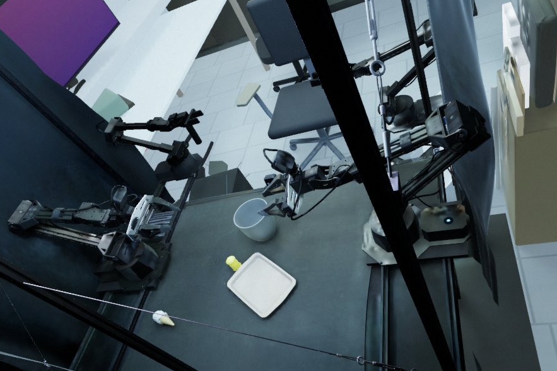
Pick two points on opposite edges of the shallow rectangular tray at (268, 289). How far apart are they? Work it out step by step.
True size: about 14.9 cm
Opposite edges: (245, 302), (277, 265)
Size in pixels = sqrt((277 - 245)^2 + (302 - 265)^2) = 49 px
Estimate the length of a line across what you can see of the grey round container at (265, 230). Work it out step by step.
True size: about 14.7 cm
Opposite edges: (242, 204), (273, 235)
Size in pixels = sqrt((273 - 242)^2 + (235 - 204)^2) = 44 px
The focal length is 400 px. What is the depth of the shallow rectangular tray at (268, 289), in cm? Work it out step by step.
Depth = focal length * true size / size in pixels = 400 * 14.9 / 49 = 121.6 cm
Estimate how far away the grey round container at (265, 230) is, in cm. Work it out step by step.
Depth = focal length * true size / size in pixels = 400 * 14.7 / 44 = 133.6 cm
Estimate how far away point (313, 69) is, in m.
2.63
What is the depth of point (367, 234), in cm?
117.9
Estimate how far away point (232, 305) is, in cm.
124.0
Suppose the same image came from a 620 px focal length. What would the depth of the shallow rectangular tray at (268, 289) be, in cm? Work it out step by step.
Depth = focal length * true size / size in pixels = 620 * 14.9 / 49 = 188.5 cm
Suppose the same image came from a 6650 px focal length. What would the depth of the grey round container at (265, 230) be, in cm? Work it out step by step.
Depth = focal length * true size / size in pixels = 6650 * 14.7 / 44 = 2221.7 cm
